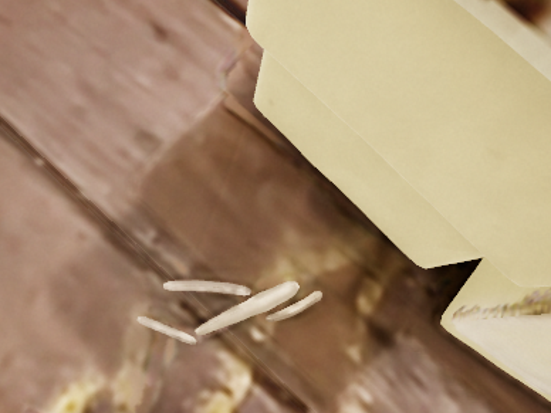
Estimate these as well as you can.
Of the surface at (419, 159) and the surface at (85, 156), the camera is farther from the surface at (85, 156).
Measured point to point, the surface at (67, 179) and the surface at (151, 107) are 4.2 cm apart.
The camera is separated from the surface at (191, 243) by 13.3 cm.
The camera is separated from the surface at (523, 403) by 13.8 cm.
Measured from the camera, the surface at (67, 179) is 13.2 cm away.
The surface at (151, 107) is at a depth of 14.5 cm.
